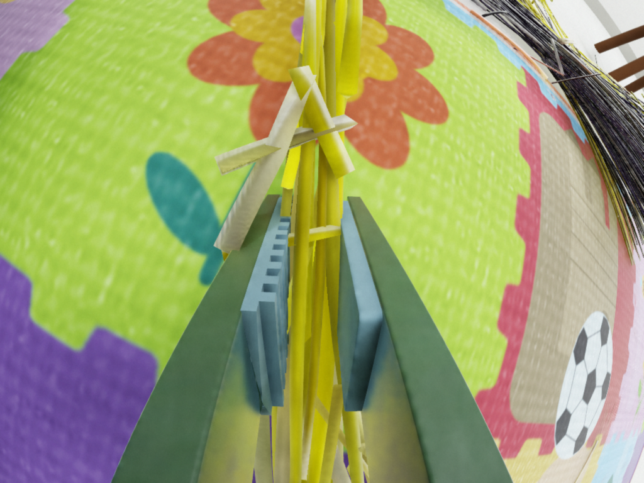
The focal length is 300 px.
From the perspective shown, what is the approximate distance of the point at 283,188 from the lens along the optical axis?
0.205 feet

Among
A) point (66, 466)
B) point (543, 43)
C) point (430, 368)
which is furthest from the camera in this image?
point (543, 43)

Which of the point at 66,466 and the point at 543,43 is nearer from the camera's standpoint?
the point at 66,466

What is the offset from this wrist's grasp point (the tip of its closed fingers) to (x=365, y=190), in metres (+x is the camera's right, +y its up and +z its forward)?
(0.021, 0.020, 0.041)

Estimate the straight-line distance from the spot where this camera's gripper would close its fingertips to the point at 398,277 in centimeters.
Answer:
4.2

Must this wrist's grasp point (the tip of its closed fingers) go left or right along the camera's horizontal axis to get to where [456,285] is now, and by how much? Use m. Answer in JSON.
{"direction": "right", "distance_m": 0.066}

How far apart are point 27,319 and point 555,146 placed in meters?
0.347

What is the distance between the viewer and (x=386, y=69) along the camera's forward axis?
14.0 centimetres

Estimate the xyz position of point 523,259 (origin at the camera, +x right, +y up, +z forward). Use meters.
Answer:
(0.119, -0.011, 0.150)

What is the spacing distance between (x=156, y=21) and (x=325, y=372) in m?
0.168

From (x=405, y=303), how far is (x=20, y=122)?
16.4cm

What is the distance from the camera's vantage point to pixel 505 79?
0.183m

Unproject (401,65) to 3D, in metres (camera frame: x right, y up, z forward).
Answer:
(0.045, 0.099, 0.145)

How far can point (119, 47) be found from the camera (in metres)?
0.098

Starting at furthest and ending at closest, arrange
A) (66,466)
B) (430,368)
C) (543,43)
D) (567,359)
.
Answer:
(543,43) > (567,359) > (66,466) > (430,368)

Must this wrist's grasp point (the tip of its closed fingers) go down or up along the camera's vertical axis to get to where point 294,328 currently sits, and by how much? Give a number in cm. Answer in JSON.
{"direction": "down", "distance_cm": 1.8}

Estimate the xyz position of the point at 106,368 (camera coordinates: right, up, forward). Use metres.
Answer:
(-0.076, -0.045, 0.080)

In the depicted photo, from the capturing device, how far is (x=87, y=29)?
0.093 m

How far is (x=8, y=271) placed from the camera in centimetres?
7.1

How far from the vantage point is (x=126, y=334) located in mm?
85

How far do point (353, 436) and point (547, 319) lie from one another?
0.528 ft

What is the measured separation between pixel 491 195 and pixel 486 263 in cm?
4.0

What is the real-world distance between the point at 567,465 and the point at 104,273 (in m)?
0.359

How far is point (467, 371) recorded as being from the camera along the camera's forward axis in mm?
125

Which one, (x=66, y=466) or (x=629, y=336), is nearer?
(x=66, y=466)

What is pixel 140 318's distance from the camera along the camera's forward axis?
0.088 m

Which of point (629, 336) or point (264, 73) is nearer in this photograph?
point (264, 73)
